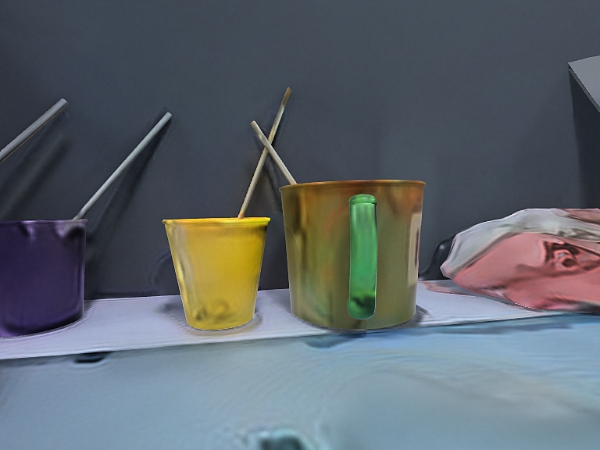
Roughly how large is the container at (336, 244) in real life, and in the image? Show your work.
True size ≈ 8.4 cm
Edge pixels: (352, 180), (352, 328)
Apparent size = 328 − 180 = 148 px
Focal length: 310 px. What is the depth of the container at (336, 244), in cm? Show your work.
Depth = focal length × true size ÷ apparent size = 310 × 8.4 ÷ 148 = 17.6 cm
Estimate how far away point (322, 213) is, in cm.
17.7
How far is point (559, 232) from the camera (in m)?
0.252
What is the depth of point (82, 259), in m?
0.208
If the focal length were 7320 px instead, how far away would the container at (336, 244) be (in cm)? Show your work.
Depth = focal length × true size ÷ apparent size = 7320 × 8.4 ÷ 148 = 415.5 cm
